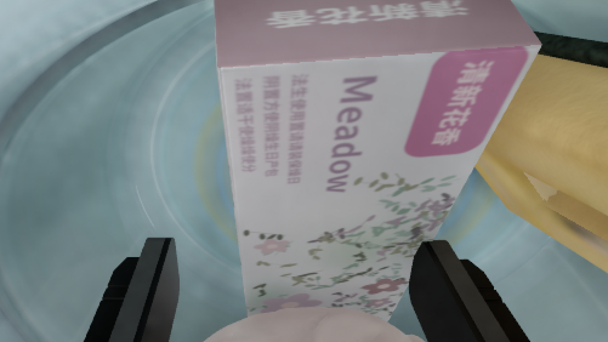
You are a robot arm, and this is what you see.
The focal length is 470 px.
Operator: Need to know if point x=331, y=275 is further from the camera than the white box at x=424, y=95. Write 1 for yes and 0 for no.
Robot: 1
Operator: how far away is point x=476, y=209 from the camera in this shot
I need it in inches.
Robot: Depth: 7.1 in.
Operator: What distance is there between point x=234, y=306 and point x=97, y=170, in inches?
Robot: ~3.7 in
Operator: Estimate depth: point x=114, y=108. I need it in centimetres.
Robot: I'd estimate 13.9 cm.
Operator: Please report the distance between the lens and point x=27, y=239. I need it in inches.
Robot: 5.2 in.
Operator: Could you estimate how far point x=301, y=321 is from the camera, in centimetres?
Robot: Point x=301, y=321 sits about 14.7 cm away.
